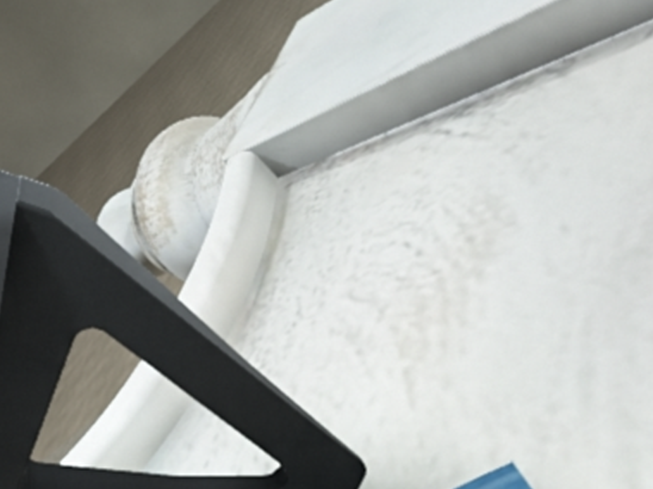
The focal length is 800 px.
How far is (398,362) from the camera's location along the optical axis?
186mm

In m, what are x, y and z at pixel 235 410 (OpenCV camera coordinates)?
(-0.016, 0.029, 0.136)

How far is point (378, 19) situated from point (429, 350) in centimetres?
15.4

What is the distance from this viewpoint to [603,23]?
0.725ft

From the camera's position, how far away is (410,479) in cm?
15.8

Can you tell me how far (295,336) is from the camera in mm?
222

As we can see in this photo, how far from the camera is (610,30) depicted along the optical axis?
222 millimetres

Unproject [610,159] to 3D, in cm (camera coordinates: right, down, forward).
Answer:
(6.4, -1.9, 18.8)

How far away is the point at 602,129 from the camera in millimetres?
198

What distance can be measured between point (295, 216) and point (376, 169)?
0.109ft

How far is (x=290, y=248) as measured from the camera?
25.9 centimetres

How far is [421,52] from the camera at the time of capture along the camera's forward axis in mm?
252

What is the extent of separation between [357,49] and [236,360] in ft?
0.591

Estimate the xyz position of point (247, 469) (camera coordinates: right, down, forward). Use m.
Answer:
(-0.020, 0.056, 0.194)

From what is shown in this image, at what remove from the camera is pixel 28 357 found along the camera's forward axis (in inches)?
4.88
